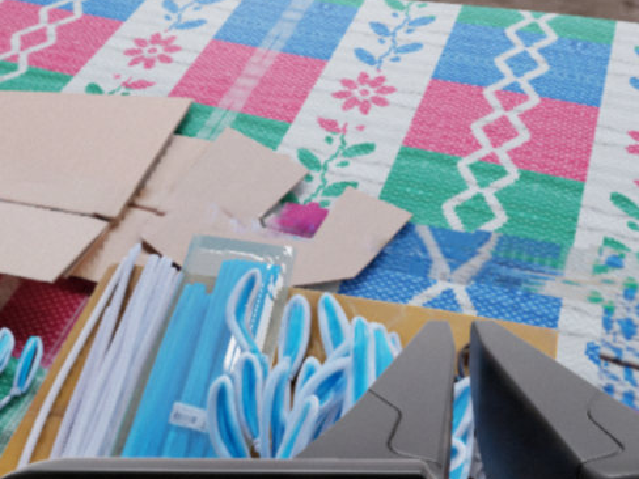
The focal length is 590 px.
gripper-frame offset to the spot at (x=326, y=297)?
75 mm left, 159 mm down and 366 mm forward
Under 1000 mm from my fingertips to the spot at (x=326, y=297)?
Yes
